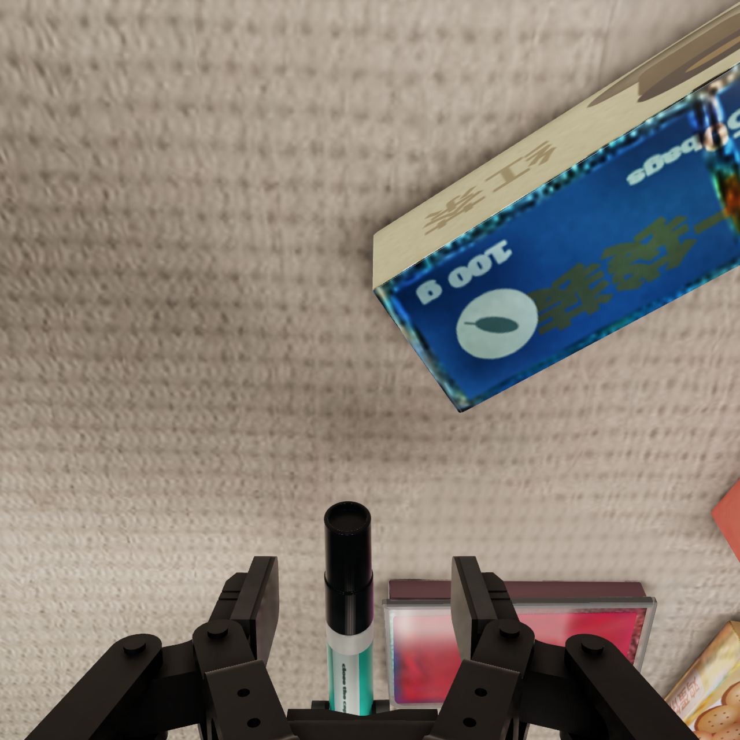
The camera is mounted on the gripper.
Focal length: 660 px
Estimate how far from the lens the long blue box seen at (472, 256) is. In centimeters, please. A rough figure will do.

18 centimeters

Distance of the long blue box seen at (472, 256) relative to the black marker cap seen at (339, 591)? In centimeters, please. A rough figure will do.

11 centimeters

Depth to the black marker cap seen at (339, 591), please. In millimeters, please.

201 millimeters

